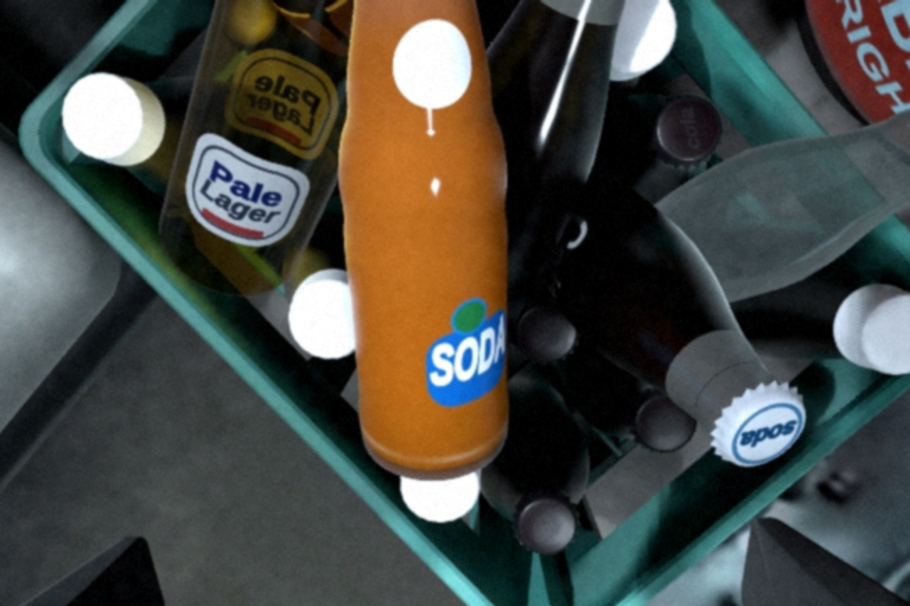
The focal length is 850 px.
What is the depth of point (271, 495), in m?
0.618
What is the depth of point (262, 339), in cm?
37.0
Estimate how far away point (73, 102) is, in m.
0.301
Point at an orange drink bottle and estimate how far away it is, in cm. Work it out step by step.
Position in the image: (448, 392)
Opposite edges: (344, 240), (507, 239)
Span in pixels = √((507 − 344)² + (240 − 239)²) = 163 px
Physical span ≈ 5.1 cm
Depth = focal length × physical span ÷ span in pixels = 850 × 5.1 ÷ 163 = 26.6 cm
